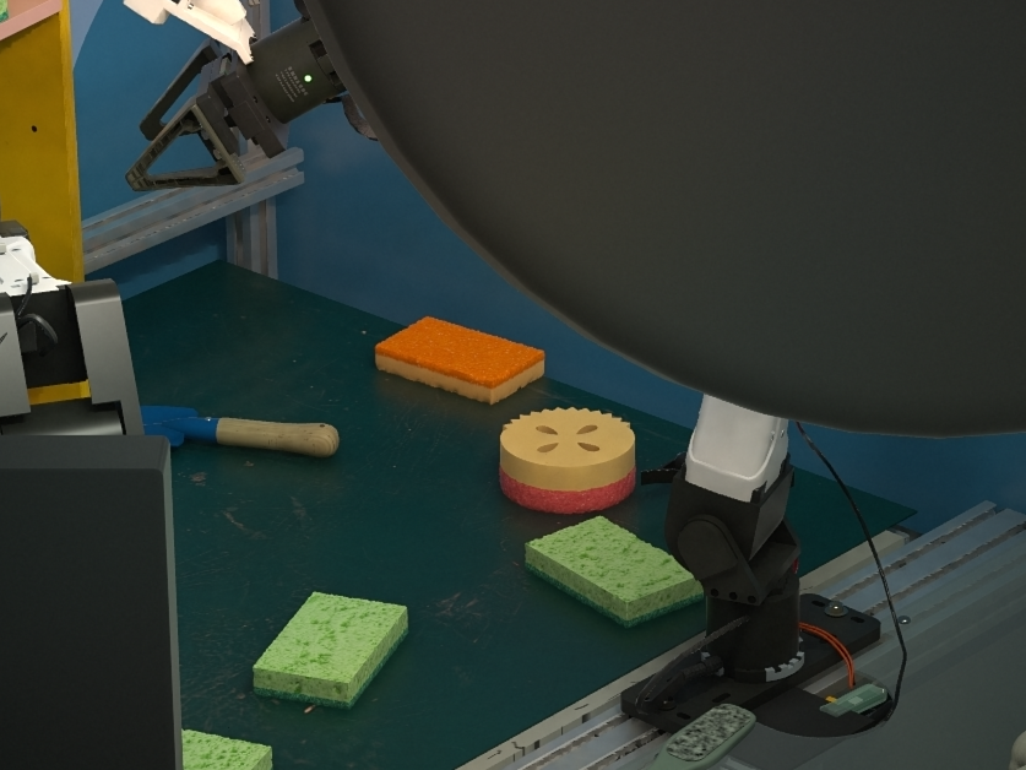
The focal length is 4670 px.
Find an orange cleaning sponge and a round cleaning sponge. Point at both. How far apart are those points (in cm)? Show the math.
Orange cleaning sponge: at (408, 350), depth: about 359.5 cm
Round cleaning sponge: at (560, 443), depth: about 340.0 cm
Offset in the image plane: about 12.8 cm
Depth offset = 359.5 - 340.0 = 19.5 cm
Total distance = sqrt(offset in the image plane^2 + depth offset^2) = sqrt(12.8^2 + 19.5^2) = 23.3 cm
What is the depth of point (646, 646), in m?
3.195
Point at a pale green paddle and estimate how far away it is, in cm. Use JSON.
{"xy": [706, 733], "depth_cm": 305.4}
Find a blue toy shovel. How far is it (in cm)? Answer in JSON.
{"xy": [303, 443], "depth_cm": 346.0}
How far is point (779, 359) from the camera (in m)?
1.808
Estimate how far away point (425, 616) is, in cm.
324.1
